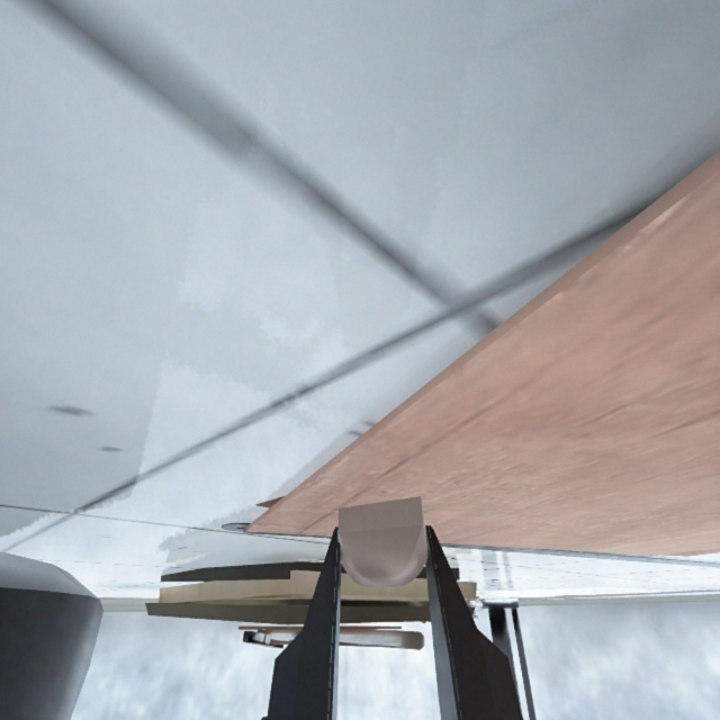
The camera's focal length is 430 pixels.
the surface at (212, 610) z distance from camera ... 0.531 metres
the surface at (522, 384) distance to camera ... 0.118 metres
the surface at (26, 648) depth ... 0.104 metres
